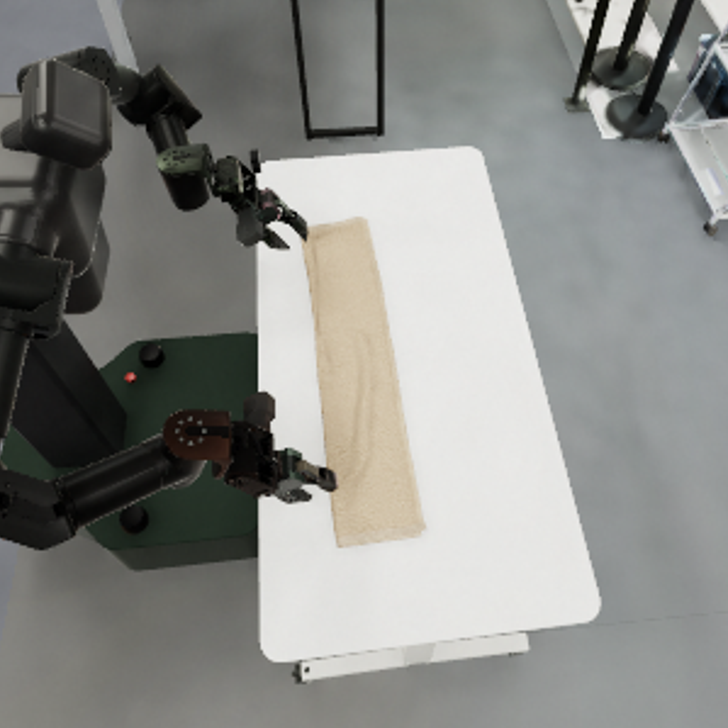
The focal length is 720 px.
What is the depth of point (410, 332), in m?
1.587
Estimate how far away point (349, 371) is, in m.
1.523
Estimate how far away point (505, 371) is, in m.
1.535
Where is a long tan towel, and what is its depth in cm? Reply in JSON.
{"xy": [339, 256], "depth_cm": 170.0}
